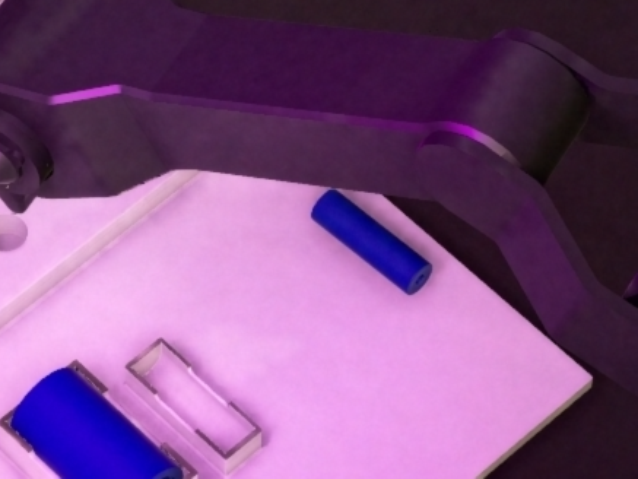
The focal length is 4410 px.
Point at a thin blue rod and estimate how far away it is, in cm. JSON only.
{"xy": [367, 234], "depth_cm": 165.0}
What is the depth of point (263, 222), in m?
1.671
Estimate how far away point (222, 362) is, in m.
1.637
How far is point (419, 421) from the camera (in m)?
1.620
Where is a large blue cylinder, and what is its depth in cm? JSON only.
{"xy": [62, 406], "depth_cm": 159.1}
